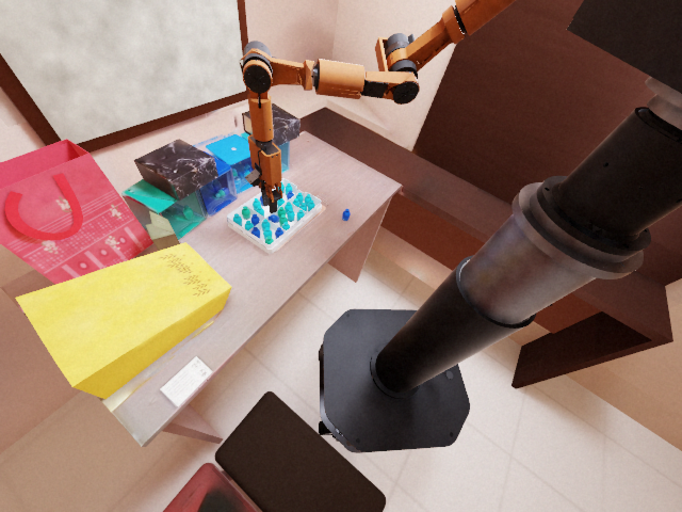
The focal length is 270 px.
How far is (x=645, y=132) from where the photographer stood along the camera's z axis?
25.9 cm

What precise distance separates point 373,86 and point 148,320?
0.649m

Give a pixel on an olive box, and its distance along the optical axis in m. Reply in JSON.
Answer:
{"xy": [156, 232], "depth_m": 0.648}

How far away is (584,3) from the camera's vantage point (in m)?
0.285

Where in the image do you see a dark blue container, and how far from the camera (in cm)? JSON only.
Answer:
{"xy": [211, 203], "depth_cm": 79.4}

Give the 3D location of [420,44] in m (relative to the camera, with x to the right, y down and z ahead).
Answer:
(0.161, -0.428, 0.545)

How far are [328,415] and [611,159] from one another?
34.87 inches

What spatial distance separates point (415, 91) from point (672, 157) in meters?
0.444

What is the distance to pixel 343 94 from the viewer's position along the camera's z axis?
1.794ft

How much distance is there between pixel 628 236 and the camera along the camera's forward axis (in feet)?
1.026

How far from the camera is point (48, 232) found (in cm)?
52.4

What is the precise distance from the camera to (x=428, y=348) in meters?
0.622

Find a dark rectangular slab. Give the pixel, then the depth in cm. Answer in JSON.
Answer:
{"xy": [306, 476], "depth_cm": 72.7}

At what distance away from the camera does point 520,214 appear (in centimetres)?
36.0

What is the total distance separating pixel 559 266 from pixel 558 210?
0.072 meters

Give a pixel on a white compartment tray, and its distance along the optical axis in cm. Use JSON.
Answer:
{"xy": [288, 233], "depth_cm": 80.4}

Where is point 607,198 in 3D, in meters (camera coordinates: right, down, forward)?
(0.291, -0.062, 0.294)

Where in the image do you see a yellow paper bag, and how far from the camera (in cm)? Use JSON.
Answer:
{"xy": [116, 323], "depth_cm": 50.8}

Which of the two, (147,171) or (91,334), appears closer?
(91,334)

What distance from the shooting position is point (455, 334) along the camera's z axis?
21.04 inches

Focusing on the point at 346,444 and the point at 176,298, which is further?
the point at 346,444

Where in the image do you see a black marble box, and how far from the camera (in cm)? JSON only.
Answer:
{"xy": [177, 168], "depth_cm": 66.4}
